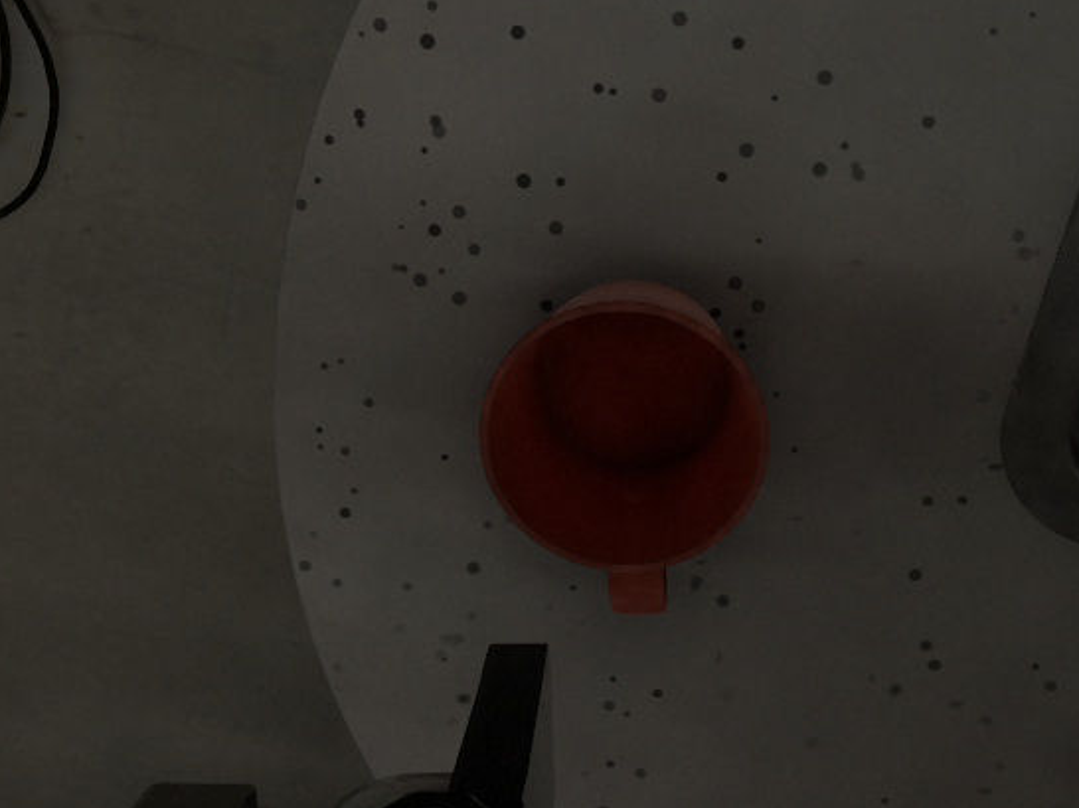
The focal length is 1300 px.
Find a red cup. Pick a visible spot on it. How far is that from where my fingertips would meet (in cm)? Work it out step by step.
Where the fingertips would meet: pixel (852, 662), depth ~ 16.4 cm
Red cup: pixel (621, 431), depth ~ 29.5 cm
Forward = object depth - fingertip depth = 29.5 - 16.4 = 13.1 cm
Right of the fingertips ~ -2.8 cm
Down from the fingertips ~ -2.0 cm
Total distance = sqrt(forward**2 + right**2 + down**2) = sqrt(13.1**2 + (-2.8)**2 + (-2.0)**2) = 13.5 cm
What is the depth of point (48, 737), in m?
1.010
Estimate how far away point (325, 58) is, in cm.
83.6
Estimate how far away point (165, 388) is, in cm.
91.4
